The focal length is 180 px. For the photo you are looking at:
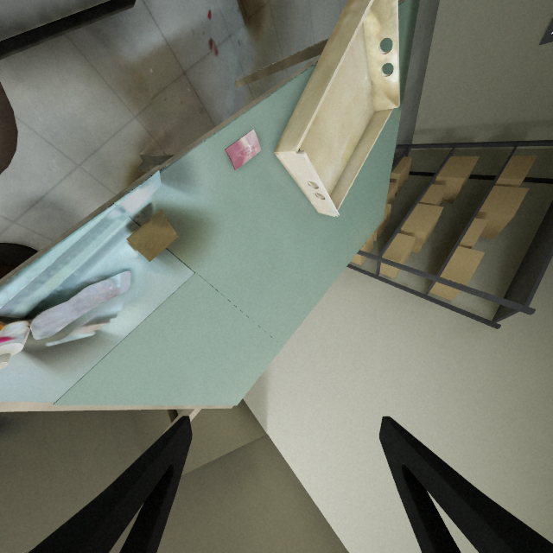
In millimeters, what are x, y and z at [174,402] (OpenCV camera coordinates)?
(-254, 312, 437)

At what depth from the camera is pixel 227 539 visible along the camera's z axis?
0.864 m

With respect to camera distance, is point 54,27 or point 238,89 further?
point 238,89

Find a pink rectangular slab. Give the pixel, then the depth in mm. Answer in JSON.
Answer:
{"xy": [242, 152], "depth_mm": 293}

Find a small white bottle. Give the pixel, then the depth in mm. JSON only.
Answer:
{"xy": [15, 335], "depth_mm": 188}

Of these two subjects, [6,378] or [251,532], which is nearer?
[6,378]

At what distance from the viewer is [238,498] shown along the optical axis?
3.482 feet

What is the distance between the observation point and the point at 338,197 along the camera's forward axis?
0.488 metres

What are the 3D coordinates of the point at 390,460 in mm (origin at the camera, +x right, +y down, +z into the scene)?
(49, 79, 76)

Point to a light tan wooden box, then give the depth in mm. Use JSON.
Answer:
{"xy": [323, 172], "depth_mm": 446}

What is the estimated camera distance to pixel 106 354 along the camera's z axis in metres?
0.286

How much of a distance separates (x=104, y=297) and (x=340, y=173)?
58.0 centimetres

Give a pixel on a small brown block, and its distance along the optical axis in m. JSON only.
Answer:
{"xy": [149, 237], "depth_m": 0.257}

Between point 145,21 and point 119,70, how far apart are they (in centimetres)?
20.3

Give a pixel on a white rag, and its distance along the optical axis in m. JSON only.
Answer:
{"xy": [63, 315], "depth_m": 0.218}

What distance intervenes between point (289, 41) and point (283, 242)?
1.374 meters

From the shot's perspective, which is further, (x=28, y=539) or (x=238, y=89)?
(x=238, y=89)

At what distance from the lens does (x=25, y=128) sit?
583 millimetres

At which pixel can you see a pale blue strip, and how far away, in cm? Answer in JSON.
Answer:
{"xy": [104, 229], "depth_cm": 22.2}

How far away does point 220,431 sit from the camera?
1.420 metres

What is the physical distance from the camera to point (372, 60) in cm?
38.8

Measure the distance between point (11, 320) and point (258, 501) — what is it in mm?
1692

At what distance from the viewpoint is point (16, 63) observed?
53.2cm
